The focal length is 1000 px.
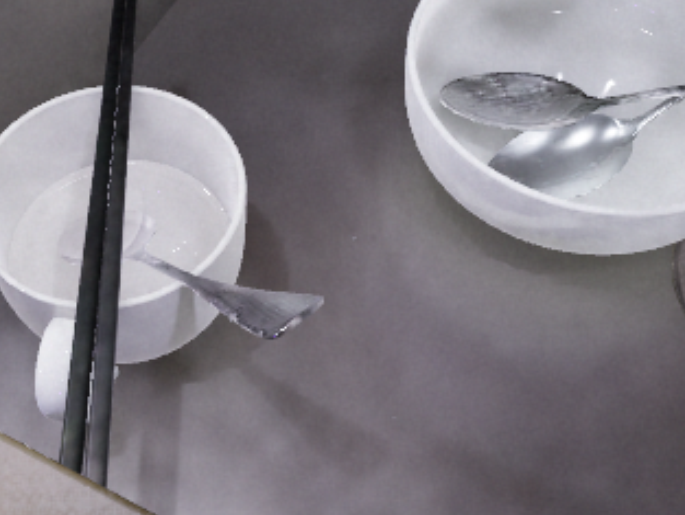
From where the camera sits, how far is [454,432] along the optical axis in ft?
1.381

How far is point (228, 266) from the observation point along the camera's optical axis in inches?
15.30

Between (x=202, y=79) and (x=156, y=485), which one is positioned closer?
(x=156, y=485)

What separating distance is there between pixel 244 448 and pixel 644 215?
0.599 feet

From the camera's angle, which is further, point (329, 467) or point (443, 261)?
point (443, 261)

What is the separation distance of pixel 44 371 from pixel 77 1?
0.732 feet

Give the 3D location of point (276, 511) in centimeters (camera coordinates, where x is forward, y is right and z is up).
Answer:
(39.5, -2.6, -10.1)

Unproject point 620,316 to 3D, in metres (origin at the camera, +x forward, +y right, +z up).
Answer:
(0.459, 0.120, -0.026)

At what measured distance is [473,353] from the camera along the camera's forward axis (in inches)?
17.49

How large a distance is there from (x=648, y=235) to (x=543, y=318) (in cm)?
6.1

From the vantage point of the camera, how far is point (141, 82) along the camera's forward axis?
0.521 meters

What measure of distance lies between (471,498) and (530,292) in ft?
0.344

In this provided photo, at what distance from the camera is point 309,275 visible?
1.517 ft

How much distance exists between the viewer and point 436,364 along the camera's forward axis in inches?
17.32

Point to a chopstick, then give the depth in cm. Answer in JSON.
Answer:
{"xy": [71, 459], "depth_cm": 31.4}

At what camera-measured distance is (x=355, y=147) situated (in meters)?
0.505

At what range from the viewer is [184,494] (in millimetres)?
396

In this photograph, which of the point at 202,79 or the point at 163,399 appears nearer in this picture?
the point at 163,399

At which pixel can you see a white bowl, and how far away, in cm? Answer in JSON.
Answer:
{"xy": [607, 169], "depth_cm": 43.6}
